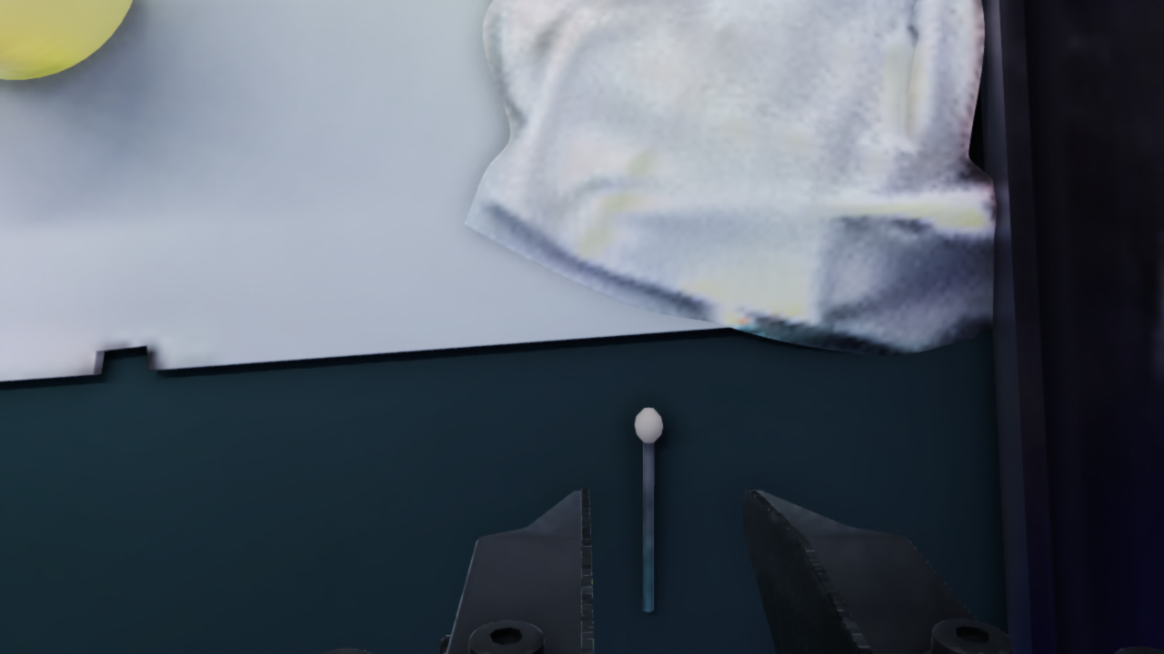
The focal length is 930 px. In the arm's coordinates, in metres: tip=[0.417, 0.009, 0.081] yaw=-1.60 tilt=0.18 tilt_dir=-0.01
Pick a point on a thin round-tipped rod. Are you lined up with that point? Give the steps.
Thin round-tipped rod: pixel (648, 430)
Spot straight below the gripper: (646, 462)
Offset right in the picture ≈ 0.001 m
Offset up in the picture ≈ 0.007 m
Picture right, in the arm's axes = (cos(yaw), sin(yaw)) = (cos(-1.60), sin(-1.60)) = (-0.029, -1.000)
Picture up, in the arm's axes = (-sin(yaw), cos(yaw)) = (1.000, -0.029)
Move = offset right * picture right + offset up * picture up = 0.001 * (-0.029, -1.000) + 0.007 * (1.000, -0.029) = (0.007, -0.001) m
Target = tip + move = (0.417, 0.009) + (0.007, -0.001) = (0.424, 0.008) m
Length of the move = sqrt(0.007^2 + (-0.001)^2) = 0.007 m
Lined up (within 0.02 m)? 0.007 < 0.02, so yes
